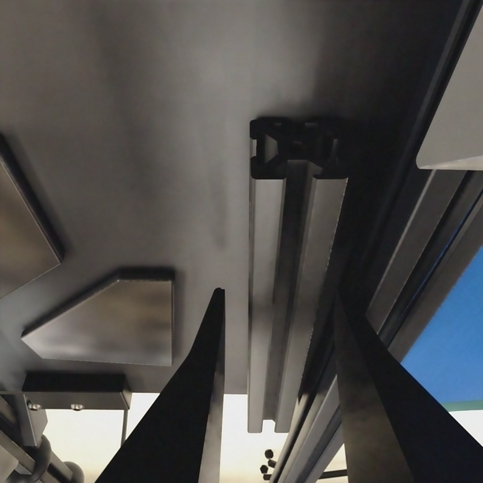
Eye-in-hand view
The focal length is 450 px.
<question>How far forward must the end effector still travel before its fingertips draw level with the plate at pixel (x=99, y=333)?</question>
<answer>0.9 inches</answer>
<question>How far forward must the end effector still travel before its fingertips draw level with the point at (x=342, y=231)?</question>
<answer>0.3 inches</answer>
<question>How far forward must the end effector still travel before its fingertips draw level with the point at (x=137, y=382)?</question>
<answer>1.9 inches</answer>
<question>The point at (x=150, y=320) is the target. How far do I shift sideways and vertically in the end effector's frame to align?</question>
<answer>left 1.8 inches and down 0.9 inches</answer>
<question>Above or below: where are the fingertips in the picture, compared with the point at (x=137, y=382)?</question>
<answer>above</answer>
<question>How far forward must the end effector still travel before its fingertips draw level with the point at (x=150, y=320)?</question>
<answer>0.8 inches</answer>
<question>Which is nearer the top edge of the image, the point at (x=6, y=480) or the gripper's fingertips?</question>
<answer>the gripper's fingertips</answer>
